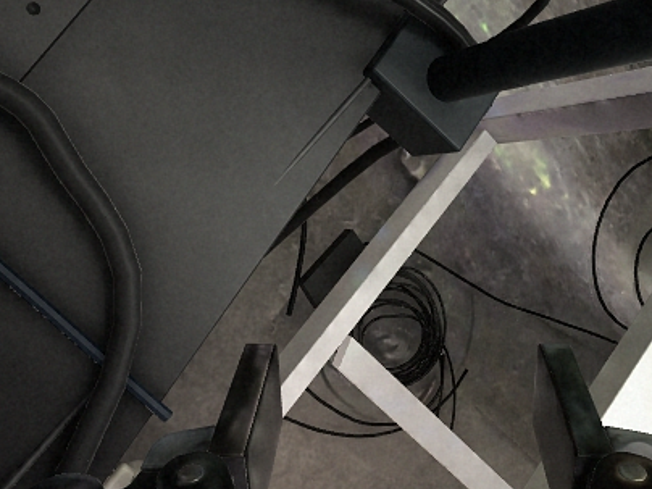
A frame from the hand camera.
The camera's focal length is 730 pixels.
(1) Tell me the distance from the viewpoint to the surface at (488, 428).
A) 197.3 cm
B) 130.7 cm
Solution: B
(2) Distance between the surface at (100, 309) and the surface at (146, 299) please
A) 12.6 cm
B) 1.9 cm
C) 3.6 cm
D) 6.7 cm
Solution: B
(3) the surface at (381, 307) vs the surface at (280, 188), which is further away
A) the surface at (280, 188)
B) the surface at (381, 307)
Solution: B
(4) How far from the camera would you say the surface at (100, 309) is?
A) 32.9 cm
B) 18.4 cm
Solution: A
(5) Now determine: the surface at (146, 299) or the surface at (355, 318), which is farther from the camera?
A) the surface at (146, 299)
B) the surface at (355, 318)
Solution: B
